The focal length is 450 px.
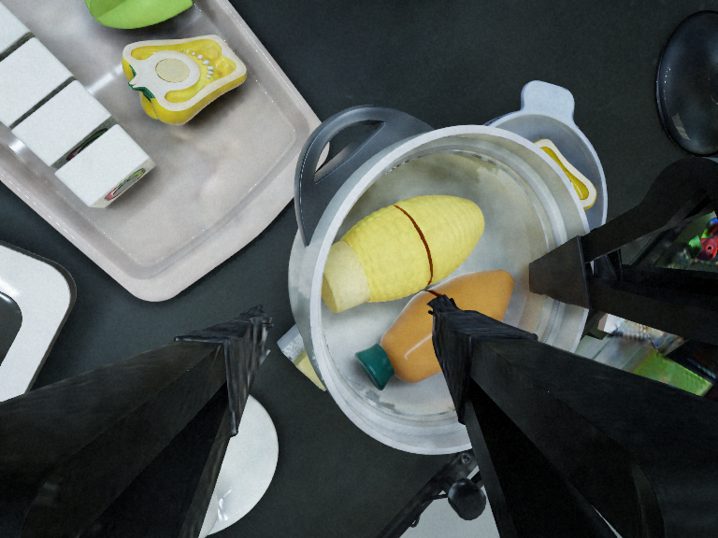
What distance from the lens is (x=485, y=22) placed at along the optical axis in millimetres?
315

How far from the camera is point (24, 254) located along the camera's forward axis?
214mm

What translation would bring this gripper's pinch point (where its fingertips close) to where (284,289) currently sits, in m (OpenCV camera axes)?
(-0.046, -0.001, 0.168)

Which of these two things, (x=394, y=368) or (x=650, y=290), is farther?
(x=394, y=368)

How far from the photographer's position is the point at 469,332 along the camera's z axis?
0.309 ft

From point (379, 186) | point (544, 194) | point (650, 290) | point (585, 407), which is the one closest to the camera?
point (585, 407)

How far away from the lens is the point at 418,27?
0.299m

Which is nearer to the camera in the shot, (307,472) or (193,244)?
(193,244)

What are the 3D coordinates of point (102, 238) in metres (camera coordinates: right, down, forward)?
(-0.142, -0.017, 0.248)

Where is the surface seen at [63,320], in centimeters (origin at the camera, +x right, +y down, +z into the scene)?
(-14.8, 2.6, 22.4)

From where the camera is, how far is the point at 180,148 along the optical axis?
0.258 metres

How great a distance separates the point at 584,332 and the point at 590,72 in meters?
0.209

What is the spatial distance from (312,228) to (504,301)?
0.327 ft

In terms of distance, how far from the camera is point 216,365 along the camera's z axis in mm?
89

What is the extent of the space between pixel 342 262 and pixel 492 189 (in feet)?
0.263

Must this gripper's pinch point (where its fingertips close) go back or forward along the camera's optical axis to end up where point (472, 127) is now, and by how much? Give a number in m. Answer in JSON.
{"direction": "forward", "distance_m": 0.026}

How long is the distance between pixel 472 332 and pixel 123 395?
0.065m

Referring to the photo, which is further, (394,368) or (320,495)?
(320,495)

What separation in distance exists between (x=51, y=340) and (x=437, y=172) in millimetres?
205

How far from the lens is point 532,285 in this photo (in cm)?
18.9

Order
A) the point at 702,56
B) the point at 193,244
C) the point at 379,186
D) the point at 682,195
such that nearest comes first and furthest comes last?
the point at 682,195
the point at 379,186
the point at 193,244
the point at 702,56

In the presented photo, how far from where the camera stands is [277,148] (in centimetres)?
27.6

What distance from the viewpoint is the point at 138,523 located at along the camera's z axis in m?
0.078

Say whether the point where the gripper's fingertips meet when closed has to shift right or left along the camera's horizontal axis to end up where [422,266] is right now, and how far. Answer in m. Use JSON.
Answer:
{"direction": "right", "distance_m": 0.027}

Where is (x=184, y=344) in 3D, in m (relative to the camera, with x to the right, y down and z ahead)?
(-0.035, 0.015, 0.091)

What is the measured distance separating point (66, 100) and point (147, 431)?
0.668ft

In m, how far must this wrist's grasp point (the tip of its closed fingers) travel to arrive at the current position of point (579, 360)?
0.060
